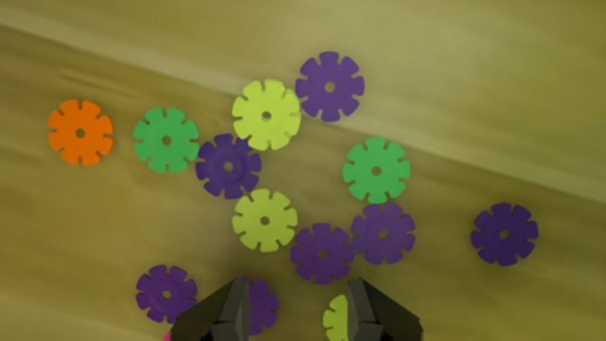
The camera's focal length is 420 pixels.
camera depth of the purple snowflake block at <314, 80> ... 20.0 cm
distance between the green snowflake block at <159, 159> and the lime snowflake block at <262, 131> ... 5.3 cm
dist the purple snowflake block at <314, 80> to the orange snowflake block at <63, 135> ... 12.6 cm
